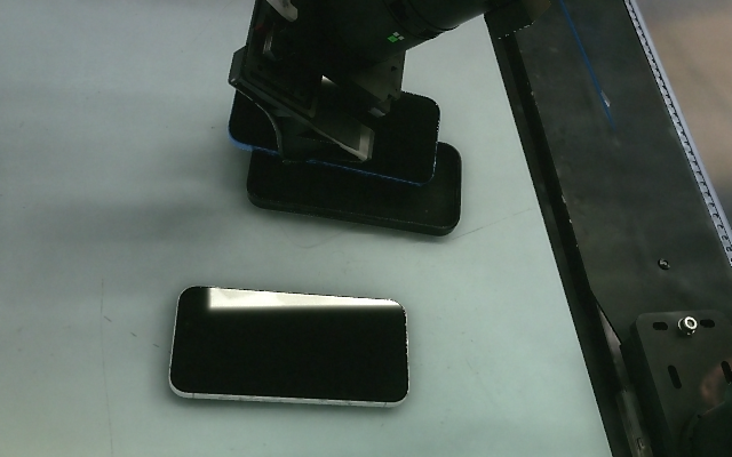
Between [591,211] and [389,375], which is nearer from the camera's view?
[389,375]

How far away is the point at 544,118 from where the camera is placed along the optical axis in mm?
633

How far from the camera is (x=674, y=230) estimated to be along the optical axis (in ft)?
1.958

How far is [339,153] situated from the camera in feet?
1.617

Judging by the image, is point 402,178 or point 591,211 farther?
point 591,211

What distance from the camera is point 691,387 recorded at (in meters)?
0.498

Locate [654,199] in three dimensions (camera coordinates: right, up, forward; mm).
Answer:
(224, 23, 609)

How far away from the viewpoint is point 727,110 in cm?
67.8

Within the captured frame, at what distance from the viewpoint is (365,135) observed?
1.552 feet

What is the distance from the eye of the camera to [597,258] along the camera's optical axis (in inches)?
22.48

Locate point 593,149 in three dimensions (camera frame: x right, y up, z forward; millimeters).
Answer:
(180, 63, 625)

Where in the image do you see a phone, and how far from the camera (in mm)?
[275, 357], 484 mm

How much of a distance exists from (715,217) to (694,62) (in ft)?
0.550

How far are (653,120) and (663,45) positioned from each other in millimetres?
97

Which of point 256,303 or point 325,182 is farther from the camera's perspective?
point 325,182

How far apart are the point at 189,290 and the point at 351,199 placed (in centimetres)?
13.4

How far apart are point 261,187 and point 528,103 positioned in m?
0.242

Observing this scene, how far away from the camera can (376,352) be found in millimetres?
498
